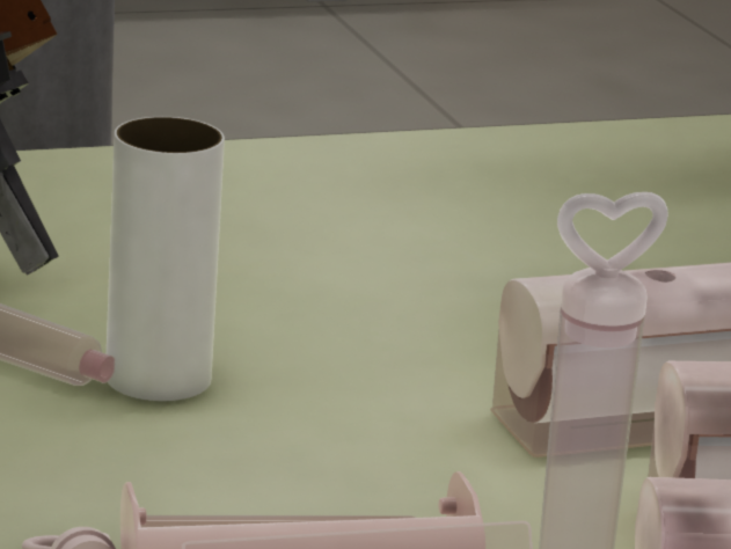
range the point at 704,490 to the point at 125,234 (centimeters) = 25.8
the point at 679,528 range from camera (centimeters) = 74.4
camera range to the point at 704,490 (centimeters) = 75.7
